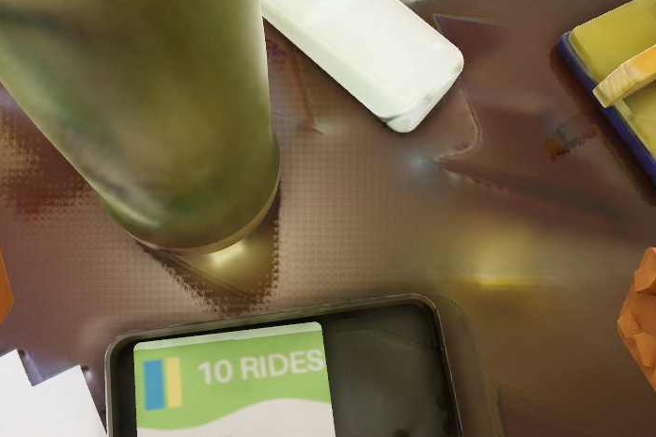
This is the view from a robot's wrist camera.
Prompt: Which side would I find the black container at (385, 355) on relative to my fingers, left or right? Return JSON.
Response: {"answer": "right"}

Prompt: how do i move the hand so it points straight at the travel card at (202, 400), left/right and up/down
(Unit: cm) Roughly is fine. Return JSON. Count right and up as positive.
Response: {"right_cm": -5, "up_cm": -15}

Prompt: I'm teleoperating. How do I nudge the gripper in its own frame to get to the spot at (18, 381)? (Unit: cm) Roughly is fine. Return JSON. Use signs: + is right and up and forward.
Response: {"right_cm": -13, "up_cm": -15, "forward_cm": 13}

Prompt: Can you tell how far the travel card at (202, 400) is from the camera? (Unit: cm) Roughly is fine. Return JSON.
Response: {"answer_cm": 26}

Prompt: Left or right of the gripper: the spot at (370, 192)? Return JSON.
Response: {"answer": "right"}

